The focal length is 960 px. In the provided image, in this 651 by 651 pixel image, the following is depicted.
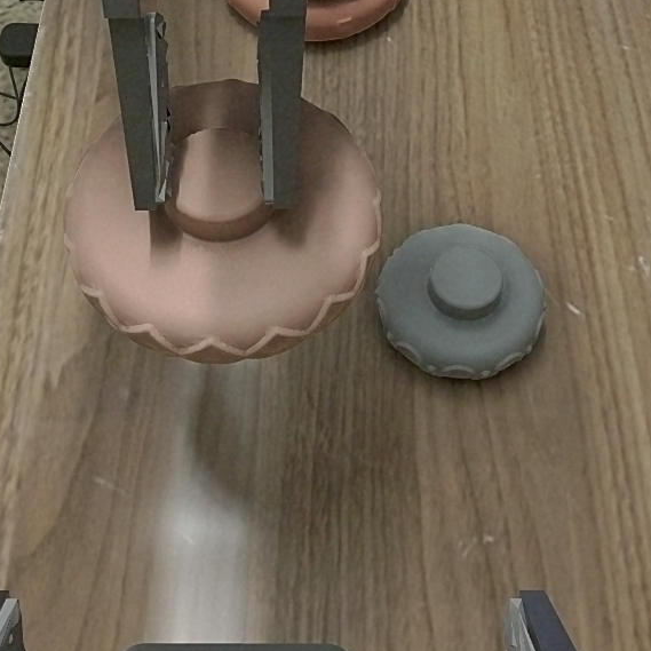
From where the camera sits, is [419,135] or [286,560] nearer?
[286,560]

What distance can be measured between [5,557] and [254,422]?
0.094 metres

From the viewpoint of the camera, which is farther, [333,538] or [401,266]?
[401,266]

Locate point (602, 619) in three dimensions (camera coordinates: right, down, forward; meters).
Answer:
(0.089, 0.094, 0.314)

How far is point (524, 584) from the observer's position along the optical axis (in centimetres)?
31.9

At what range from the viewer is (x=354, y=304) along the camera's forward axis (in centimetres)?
36.2

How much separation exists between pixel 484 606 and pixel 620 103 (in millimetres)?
219

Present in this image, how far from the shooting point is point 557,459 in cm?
33.7

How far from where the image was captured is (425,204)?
1.255ft

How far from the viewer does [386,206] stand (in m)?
0.382

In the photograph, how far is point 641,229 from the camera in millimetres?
379

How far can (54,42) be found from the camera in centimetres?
41.7

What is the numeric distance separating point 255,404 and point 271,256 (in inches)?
5.39

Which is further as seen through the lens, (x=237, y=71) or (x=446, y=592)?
(x=237, y=71)

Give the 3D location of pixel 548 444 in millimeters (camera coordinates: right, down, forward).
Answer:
(78, 42, 339)

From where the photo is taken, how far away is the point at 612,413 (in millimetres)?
345

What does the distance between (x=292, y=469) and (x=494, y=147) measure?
0.160m
